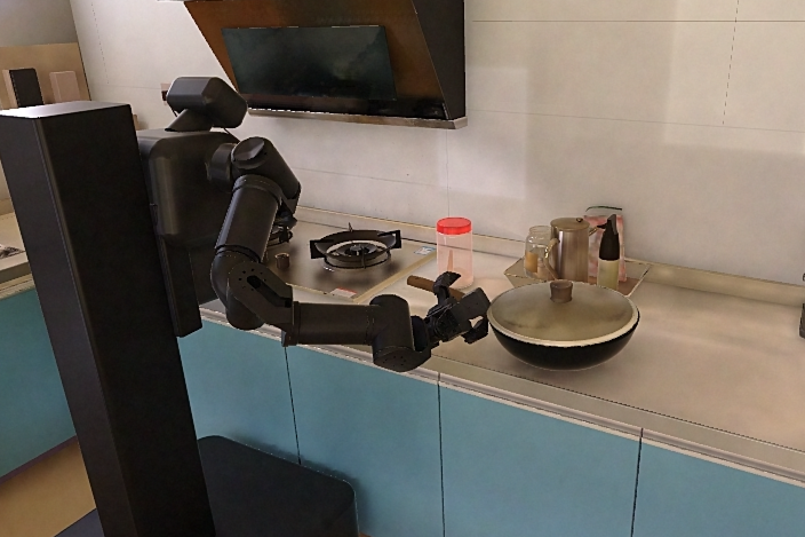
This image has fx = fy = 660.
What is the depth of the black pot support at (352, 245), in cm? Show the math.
Actual span ≈ 27.6 cm
Opposite edges: (310, 245), (401, 245)
Span in the image = 401 - 310 = 91 px
Distance from the camera = focal length * actual span / span in the image = 660 * 27.6 / 91 = 200.2 cm
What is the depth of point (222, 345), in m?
1.90
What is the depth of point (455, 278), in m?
1.47
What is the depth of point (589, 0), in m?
1.71
